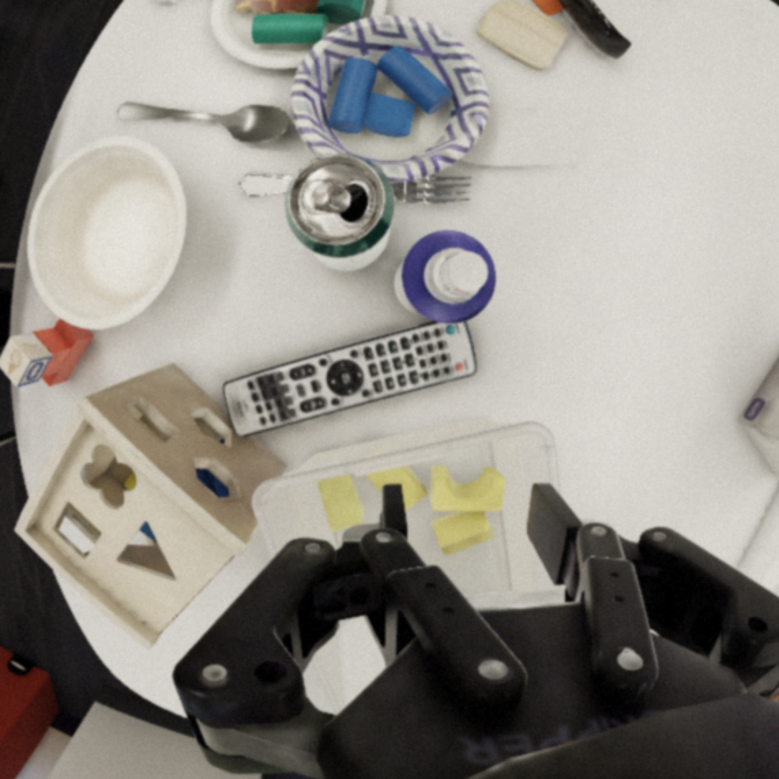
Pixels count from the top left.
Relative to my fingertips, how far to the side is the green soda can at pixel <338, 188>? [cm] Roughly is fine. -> Left: 5 cm.
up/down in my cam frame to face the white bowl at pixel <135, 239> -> Up.
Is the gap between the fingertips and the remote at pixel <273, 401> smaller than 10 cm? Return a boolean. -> False
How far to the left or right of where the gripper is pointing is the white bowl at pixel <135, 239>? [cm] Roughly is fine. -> Left: 24 cm.
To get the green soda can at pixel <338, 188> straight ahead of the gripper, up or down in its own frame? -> Up.
